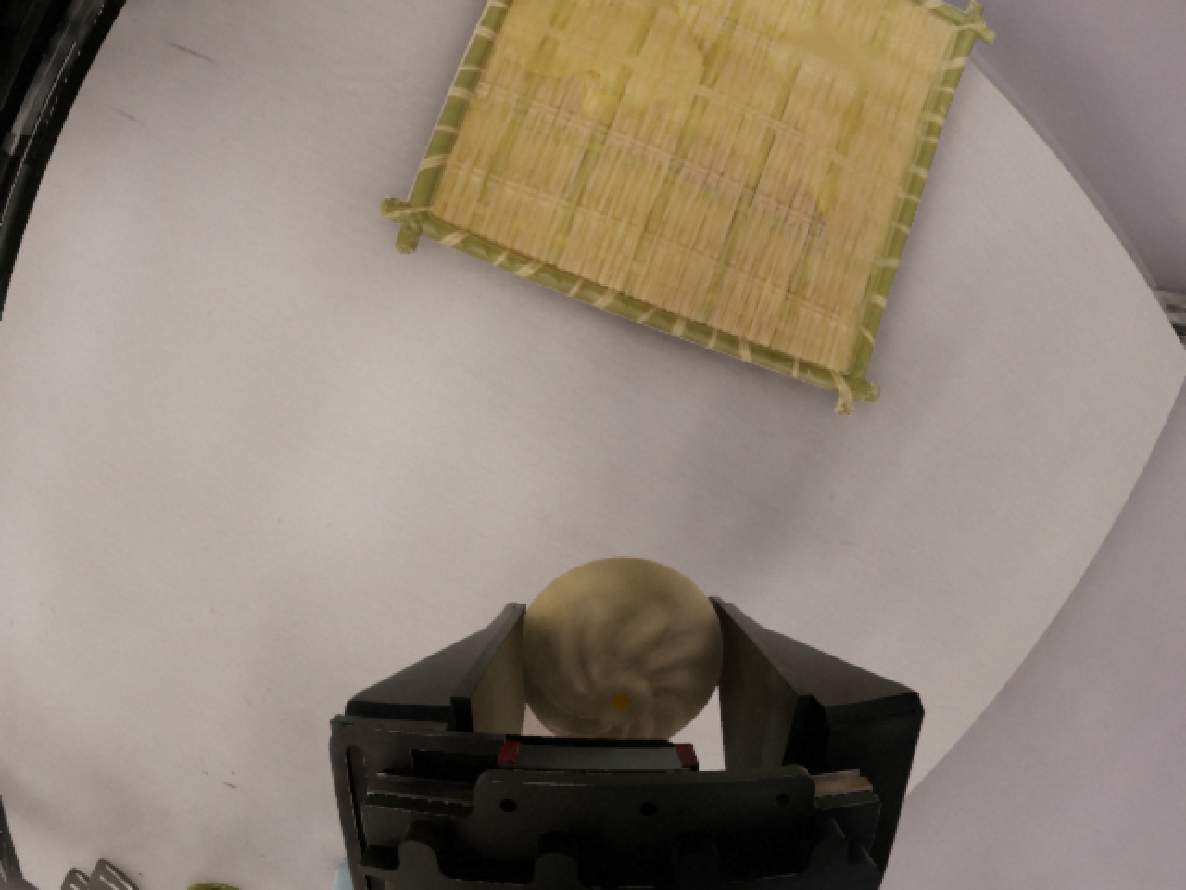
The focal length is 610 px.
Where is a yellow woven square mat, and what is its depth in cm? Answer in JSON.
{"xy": [616, 115], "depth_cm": 22.5}
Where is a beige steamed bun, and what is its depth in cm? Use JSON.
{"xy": [658, 649], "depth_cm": 14.2}
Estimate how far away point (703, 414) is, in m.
0.275
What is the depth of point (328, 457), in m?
0.263
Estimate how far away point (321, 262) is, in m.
0.238
